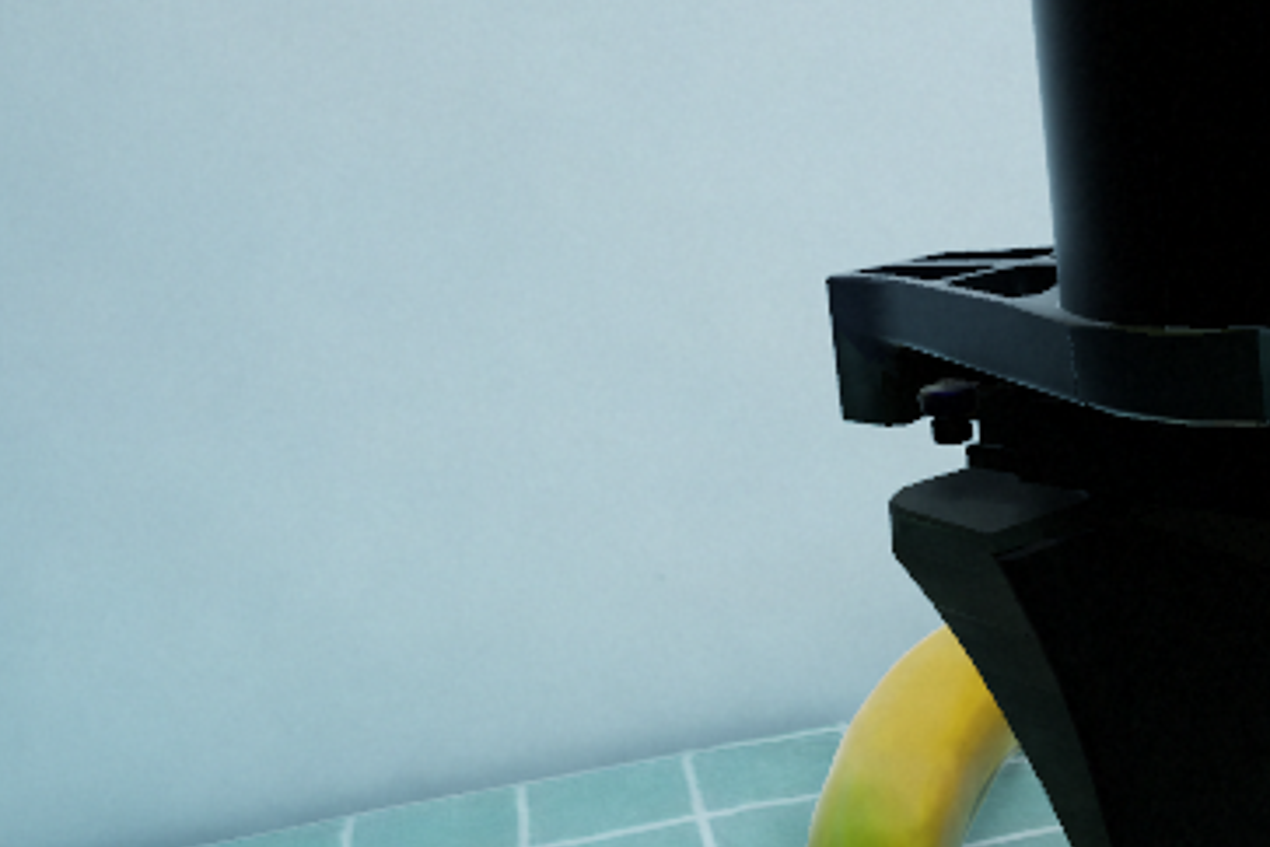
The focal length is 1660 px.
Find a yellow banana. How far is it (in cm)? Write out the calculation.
Location: (942, 771)
Opposite edges: (833, 764), (968, 832)
Apparent size = sqrt((968 - 833)^2 + (832 - 764)^2) = 151 px
Physical size: about 3.6 cm
Distance from the camera = focal length * physical size / apparent size = 1660 * 3.6 / 151 = 39.6 cm
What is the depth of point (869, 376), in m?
0.20
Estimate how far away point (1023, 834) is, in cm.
41.9
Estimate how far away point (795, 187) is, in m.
0.47
